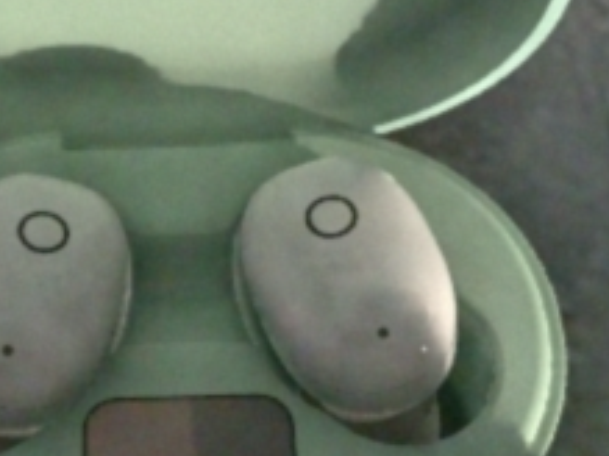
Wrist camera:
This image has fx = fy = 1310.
How far does the white earbud at pixel (6, 279) lie from the point of view of this shot? Answer: Close to 96 mm.
Tell me the distance between the spot at (62, 159) and the white earbud at pixel (6, 279). Answer: My estimate is 17 mm.
What depth does the camera see the spot at (176, 132) at? Answer: Roughly 116 mm.
